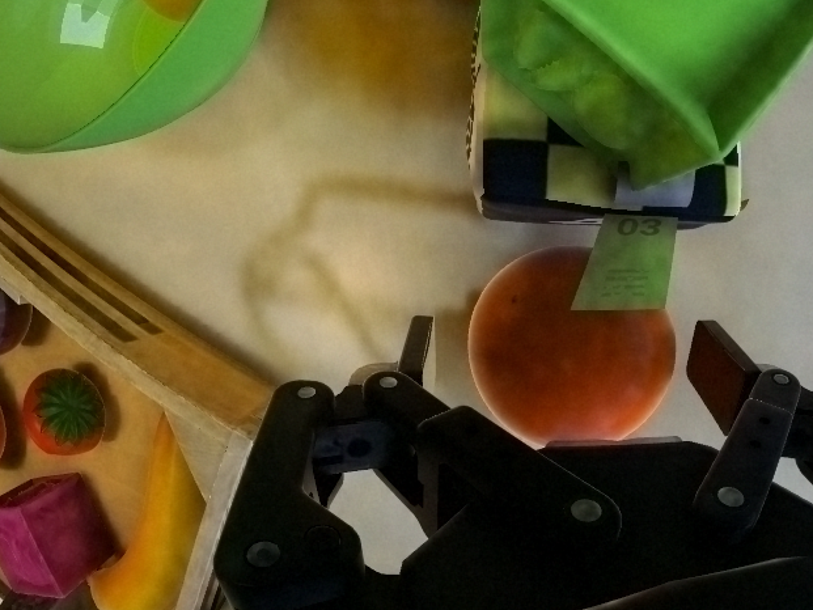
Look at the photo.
1. How far must the arm move sideways so the gripper is aligned with the green bowl at column 106, row 72?
A. 216 millimeters to the right
B. 216 millimeters to the left
B
2. With 30 millimeters more along my pointing direction, would I still be short of the green bowl at column 106, row 72?
A. Yes
B. No
A
3. Going 80 millimeters along the direction the fingers point: short of pixel column 406, row 250 still?
A. Yes
B. No
B
4. Fingertips to pixel column 363, row 329: how far?
A. 46 millimeters
B. 86 millimeters
C. 160 millimeters
B
5. In which direction and by how much should the end effector translate sideways to align with pixel column 190, row 151?
A. 163 millimeters to the left
B. 163 millimeters to the right
A
6. In the wrist cam view, is the green bowl at column 106, row 72 up or down from where the gripper points, and by how much?
A. 105 millimeters up
B. 105 millimeters down
A
7. Where is pixel column 406, row 250 left-right relative to the gripper fingers, and how far?
A. 59 millimeters to the left
B. 59 millimeters to the right
A
8. Along the gripper's forward direction, how far do the fingertips have left to pixel column 190, row 151?
A. 123 millimeters
B. 59 millimeters
B
